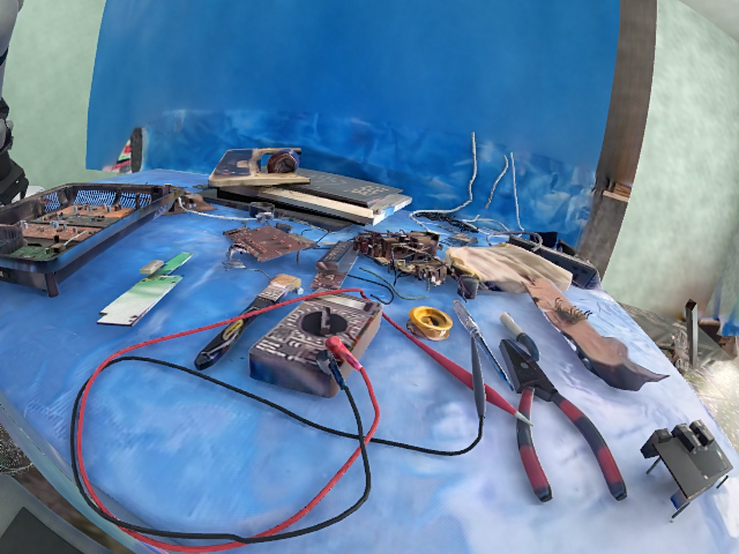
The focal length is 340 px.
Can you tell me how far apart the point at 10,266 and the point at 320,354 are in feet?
1.067

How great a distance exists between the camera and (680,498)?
112 millimetres

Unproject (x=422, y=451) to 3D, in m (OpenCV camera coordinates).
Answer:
(0.032, 0.105, 0.185)

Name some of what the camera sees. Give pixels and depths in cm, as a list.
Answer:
- dark panel [243, 165]: 64.3 cm
- brown irregular strip [546, 296]: 39.4 cm
- pliers [524, 371]: 26.7 cm
- long green circuit board [143, 300]: 23.9 cm
- multimeter [314, 364]: 21.0 cm

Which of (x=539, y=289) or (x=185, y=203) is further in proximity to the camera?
(x=185, y=203)

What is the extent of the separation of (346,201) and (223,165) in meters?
0.283

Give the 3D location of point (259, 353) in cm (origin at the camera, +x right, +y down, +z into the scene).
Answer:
(-7.2, 5.0, 21.2)

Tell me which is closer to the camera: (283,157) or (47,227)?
(47,227)

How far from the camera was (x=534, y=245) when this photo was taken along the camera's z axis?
56.4 cm

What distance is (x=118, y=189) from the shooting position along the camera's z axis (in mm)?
502

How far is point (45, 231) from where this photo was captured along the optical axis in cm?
34.1

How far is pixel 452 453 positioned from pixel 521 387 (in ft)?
0.327

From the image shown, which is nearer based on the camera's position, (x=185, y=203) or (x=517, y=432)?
(x=517, y=432)

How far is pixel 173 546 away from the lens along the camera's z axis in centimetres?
9.7

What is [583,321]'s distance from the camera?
31.2 cm

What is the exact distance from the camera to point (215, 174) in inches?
23.24

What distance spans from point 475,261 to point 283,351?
0.313m

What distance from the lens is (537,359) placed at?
287 mm
